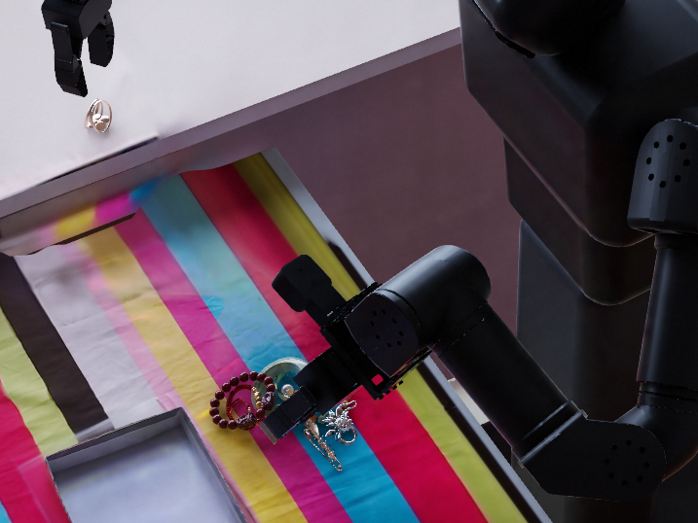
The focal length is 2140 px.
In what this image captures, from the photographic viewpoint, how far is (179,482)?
248.5 cm

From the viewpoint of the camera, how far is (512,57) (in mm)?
2286

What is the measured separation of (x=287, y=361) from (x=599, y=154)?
54.4 centimetres

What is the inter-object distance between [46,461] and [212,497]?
197 mm

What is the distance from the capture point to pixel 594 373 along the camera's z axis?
257.7 centimetres

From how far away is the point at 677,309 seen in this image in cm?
212.7

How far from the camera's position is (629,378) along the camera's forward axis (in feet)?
8.578

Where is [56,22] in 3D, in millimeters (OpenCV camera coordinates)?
(-358, -293, 2627)

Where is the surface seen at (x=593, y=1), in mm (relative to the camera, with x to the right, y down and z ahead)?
(245, -261, 2152)

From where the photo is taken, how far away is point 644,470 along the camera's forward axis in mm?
2084

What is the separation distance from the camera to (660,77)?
217.8 centimetres

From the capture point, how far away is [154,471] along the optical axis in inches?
98.31

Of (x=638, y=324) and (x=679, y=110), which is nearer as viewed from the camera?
(x=679, y=110)

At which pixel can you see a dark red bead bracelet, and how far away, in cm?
[233, 425], 252.1 cm

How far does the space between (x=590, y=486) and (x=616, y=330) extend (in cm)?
47.0

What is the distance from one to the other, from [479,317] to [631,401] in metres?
0.556

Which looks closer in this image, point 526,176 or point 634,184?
point 634,184
